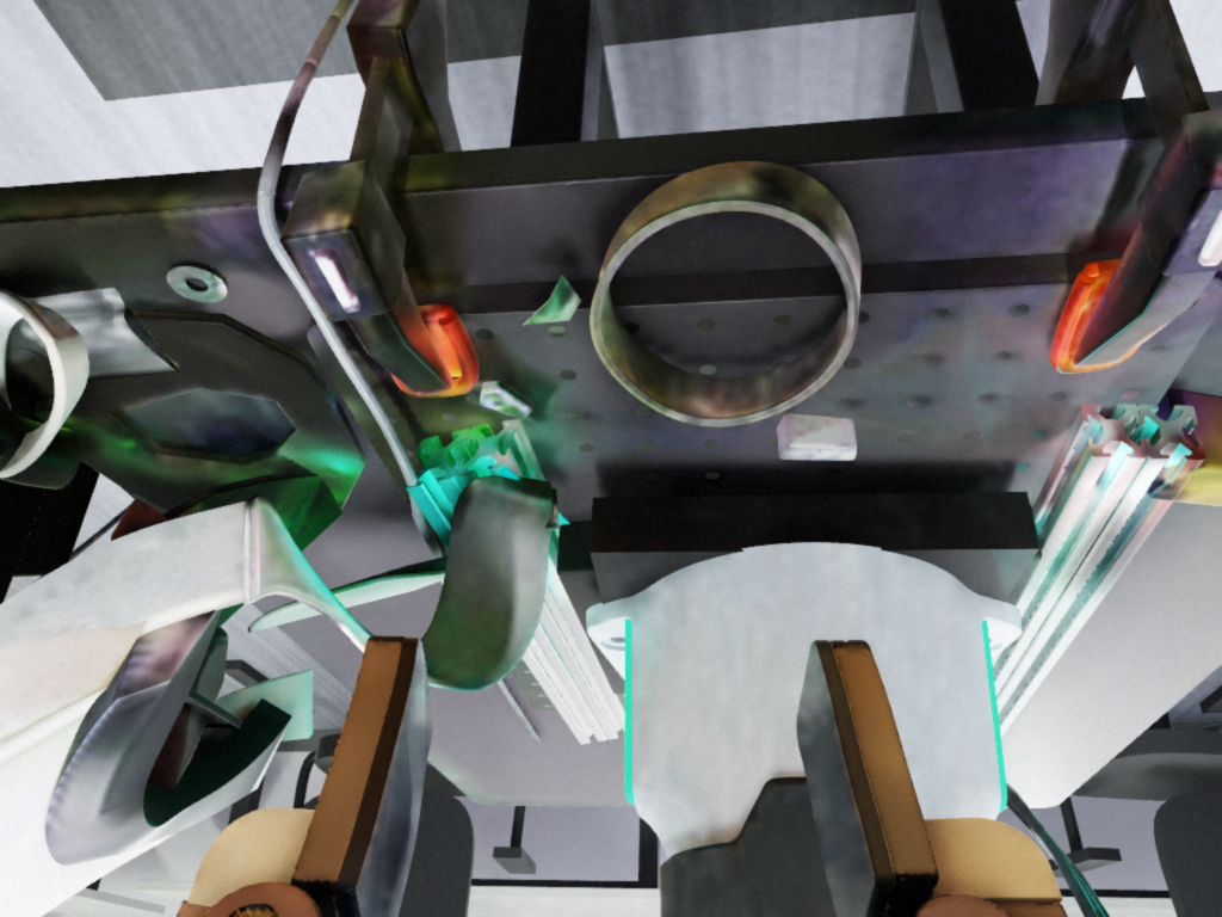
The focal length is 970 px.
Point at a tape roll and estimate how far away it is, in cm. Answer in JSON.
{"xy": [824, 226], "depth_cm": 27.5}
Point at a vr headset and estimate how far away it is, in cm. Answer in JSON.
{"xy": [127, 763], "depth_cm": 32.5}
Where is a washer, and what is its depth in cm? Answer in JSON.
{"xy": [220, 290], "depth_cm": 33.5}
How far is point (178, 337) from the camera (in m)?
0.355
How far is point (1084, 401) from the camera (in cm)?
35.7
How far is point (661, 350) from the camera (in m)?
0.339
